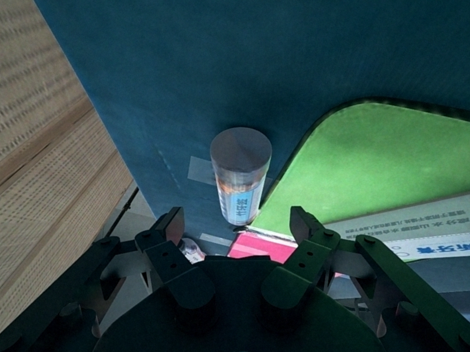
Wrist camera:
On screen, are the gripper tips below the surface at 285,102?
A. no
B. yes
B.
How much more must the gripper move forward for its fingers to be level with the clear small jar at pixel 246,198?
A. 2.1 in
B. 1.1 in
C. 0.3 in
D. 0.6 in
B.
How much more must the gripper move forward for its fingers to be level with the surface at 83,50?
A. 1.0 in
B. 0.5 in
A.
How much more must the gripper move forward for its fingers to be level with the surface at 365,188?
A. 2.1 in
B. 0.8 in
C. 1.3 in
A.
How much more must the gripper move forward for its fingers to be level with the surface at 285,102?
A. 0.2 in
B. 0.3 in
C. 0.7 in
C.
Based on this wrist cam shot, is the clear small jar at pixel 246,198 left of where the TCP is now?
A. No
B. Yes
A.
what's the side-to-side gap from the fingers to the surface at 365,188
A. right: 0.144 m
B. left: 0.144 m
A.
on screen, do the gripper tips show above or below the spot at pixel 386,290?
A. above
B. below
A.
